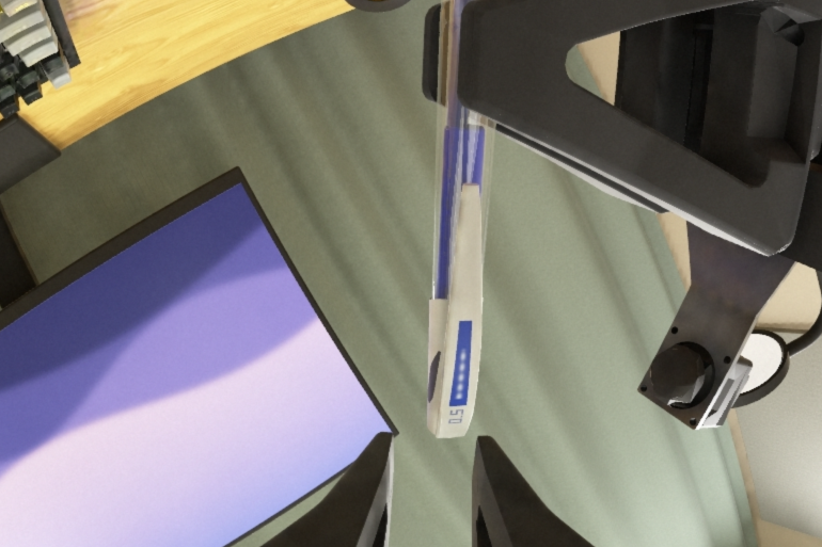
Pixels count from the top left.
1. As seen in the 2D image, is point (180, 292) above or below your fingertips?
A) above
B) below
A
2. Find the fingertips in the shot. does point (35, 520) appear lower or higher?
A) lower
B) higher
A
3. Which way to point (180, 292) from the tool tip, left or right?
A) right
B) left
B
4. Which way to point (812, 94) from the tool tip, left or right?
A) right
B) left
A
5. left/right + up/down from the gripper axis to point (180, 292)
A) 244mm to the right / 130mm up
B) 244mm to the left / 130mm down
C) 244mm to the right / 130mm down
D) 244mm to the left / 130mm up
B
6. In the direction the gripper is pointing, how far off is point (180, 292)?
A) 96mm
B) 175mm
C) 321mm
C
